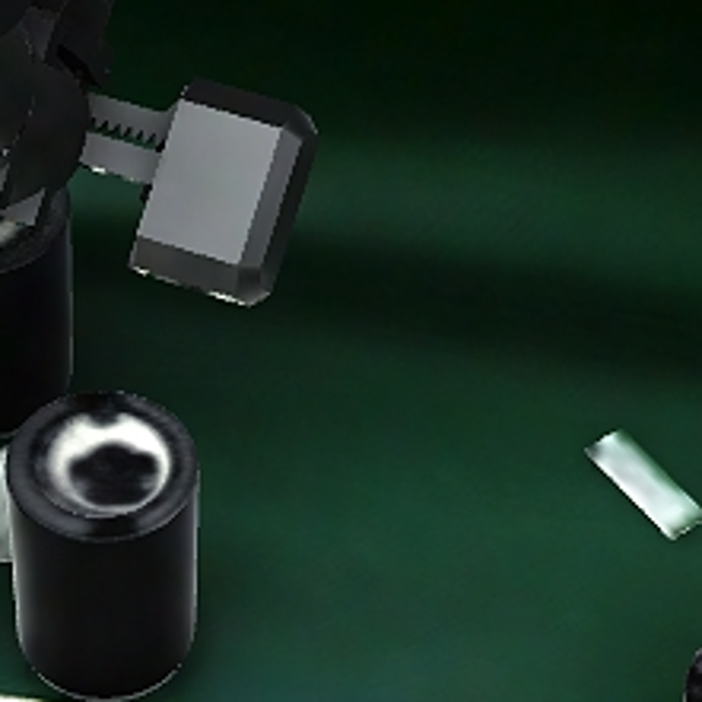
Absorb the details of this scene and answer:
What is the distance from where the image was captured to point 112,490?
1.471 meters

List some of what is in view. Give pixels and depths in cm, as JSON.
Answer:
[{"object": "small white scrap", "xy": [652, 484], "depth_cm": 159.3}]

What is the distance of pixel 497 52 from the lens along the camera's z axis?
5.666ft

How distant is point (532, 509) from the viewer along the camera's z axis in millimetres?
1588

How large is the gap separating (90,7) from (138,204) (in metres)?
0.276

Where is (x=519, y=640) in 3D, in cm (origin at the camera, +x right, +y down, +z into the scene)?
(5.6, 9.7, 155.2)

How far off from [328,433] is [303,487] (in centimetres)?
2.6

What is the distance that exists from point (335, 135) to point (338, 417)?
5.25 inches

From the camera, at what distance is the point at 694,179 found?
1688mm

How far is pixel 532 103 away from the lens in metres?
1.711

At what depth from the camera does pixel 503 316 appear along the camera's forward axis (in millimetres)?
1644

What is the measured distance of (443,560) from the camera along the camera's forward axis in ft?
5.160

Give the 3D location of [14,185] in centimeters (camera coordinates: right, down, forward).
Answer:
(-10.1, -4.9, 139.4)

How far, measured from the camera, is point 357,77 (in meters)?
1.717
